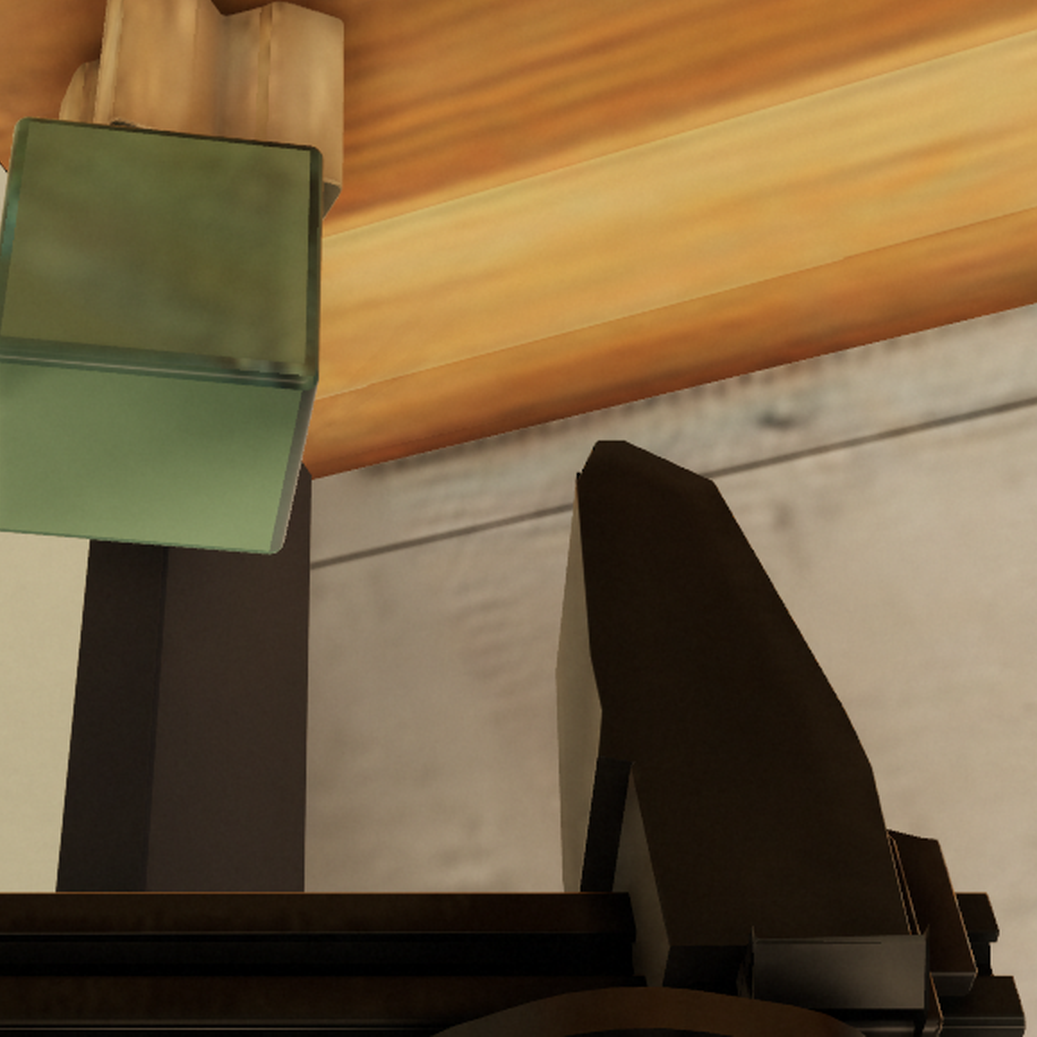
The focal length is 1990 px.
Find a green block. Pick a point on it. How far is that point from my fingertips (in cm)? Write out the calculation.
Where the fingertips would meet: pixel (243, 535), depth ≈ 15.9 cm
Green block: pixel (206, 400), depth ≈ 17.7 cm
Ahead = object depth - fingertip depth = 17.7 - 15.9 = 1.8 cm
Right of the fingertips ≈ -0.4 cm
Down from the fingertips ≈ -1.1 cm
Straight-line distance = sqrt(ahead^2 + right^2 + down^2) = sqrt(1.8^2 + (-0.4)^2 + (-1.1)^2) = 2.1 cm
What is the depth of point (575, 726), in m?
0.143
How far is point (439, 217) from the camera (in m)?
0.237
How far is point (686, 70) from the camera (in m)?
0.218
